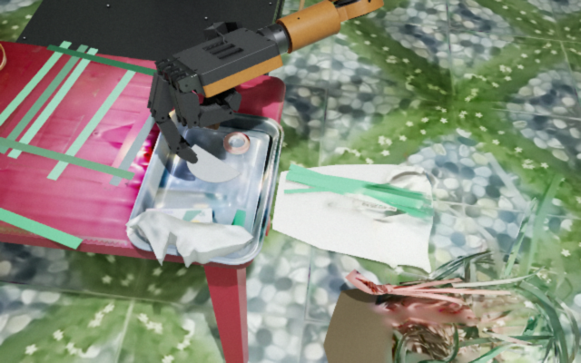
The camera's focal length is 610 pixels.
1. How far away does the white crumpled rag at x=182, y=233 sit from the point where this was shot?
~34.0 inches
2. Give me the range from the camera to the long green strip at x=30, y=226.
~36.0 inches
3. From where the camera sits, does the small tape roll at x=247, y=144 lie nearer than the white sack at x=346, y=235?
yes
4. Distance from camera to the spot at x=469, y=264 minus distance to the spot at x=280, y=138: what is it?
~16.9 inches
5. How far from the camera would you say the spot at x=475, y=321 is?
~53.3 inches
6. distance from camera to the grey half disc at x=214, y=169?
~39.5 inches
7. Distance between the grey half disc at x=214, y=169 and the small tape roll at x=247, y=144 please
~2.9 inches
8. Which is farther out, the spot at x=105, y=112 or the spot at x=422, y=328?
the spot at x=422, y=328
